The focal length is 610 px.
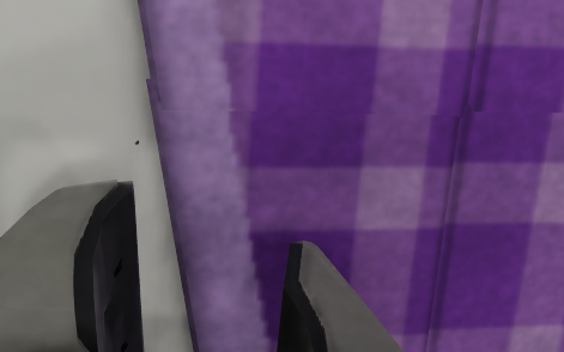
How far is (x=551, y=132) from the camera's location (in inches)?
5.68

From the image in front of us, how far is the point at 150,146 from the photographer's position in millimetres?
126

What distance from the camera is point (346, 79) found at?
5.05 inches

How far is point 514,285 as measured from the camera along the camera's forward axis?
0.153 m

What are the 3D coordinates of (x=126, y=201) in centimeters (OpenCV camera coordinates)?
(-2.3, 0.4, 8.9)

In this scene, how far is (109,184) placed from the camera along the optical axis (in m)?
0.090

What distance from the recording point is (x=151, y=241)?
13.2 centimetres

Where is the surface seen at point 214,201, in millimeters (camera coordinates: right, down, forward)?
(-14, 5, 128)

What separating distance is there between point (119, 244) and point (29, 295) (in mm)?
18

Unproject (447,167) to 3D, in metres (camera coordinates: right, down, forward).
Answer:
(0.035, -0.002, 0.140)

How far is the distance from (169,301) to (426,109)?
0.230 ft

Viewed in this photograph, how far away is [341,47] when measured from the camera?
0.414 ft

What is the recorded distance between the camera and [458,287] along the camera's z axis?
0.489 feet

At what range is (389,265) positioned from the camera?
0.469 feet
